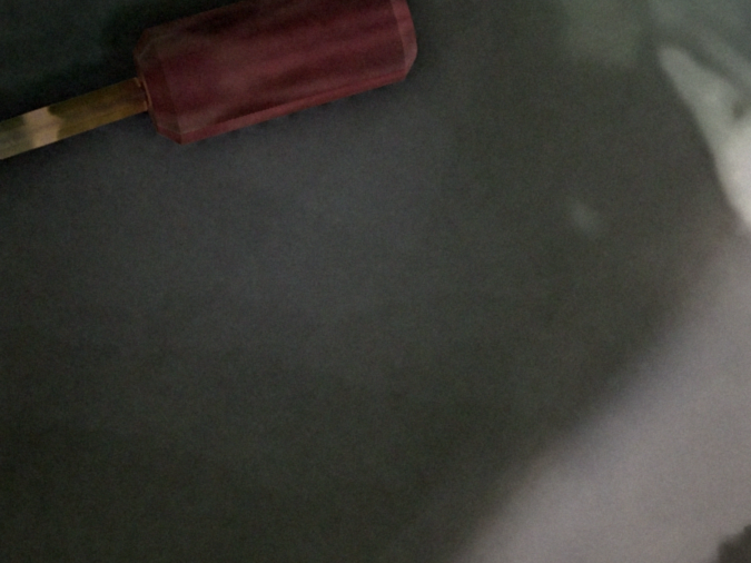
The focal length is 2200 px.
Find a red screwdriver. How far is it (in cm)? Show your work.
Location: (204, 86)
Edge pixels: (185, 17), (219, 134)
Size in the image = sqrt((219 - 185)^2 + (134 - 17)^2) = 122 px
True size: about 2.0 cm
Depth = focal length * true size / size in the image = 2200 * 2.0 / 122 = 36.1 cm
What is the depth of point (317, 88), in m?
0.37
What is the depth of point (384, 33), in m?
0.37
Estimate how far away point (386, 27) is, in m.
0.37
